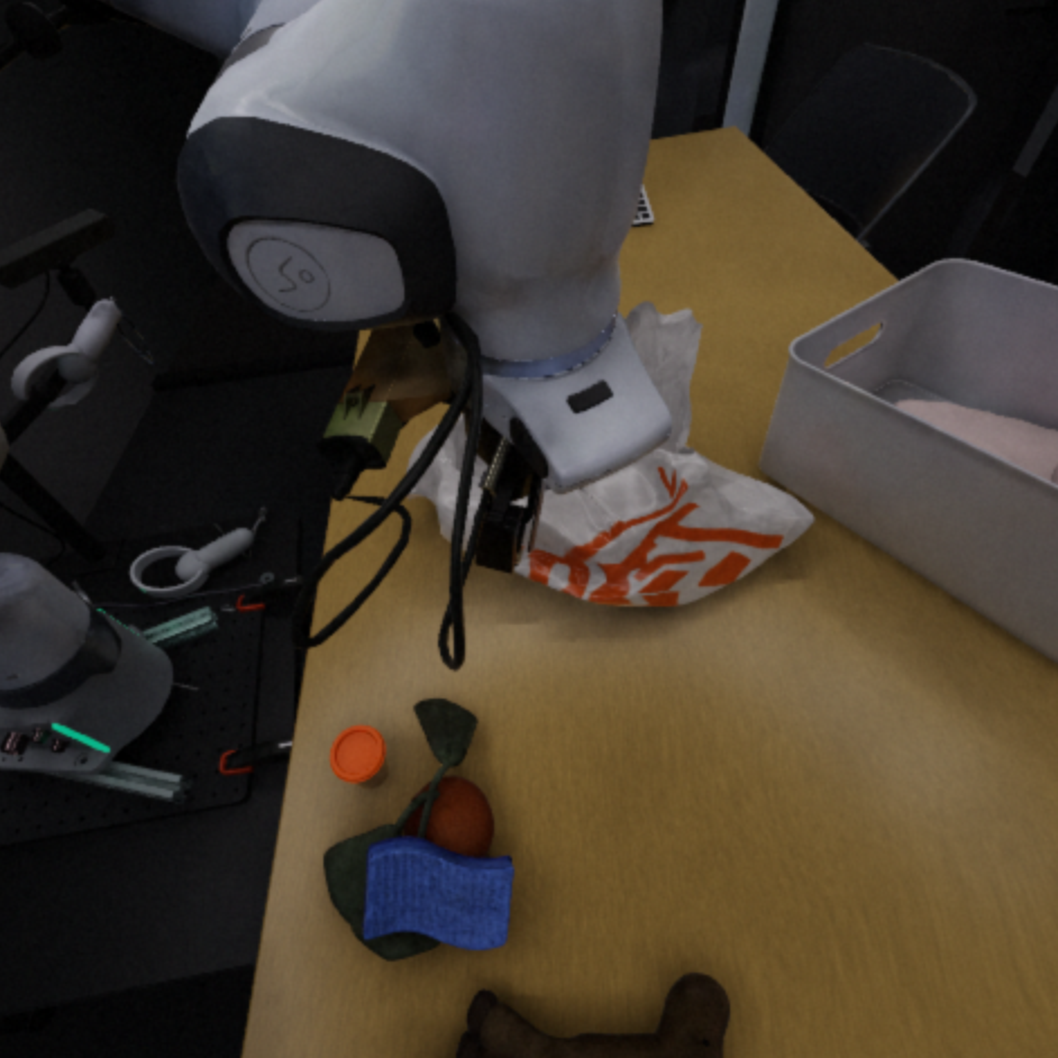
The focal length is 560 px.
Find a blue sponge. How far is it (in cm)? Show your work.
Pixel: (477, 919)
Endpoints: (366, 884), (509, 900)
Span in the image = sqrt((509 - 366)^2 + (900 - 884)^2) = 144 px
Real span ≈ 10.8 cm
Distance from the camera = focal length * real span / span in the image = 560 * 10.8 / 144 = 42.0 cm
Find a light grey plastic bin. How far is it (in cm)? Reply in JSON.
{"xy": [973, 504], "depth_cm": 51.0}
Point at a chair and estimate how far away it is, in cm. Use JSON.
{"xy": [917, 111], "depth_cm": 106.2}
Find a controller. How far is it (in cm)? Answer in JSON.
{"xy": [241, 537], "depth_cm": 84.2}
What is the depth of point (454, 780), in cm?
47.9
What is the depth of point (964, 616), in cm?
56.2
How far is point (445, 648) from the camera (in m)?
0.25
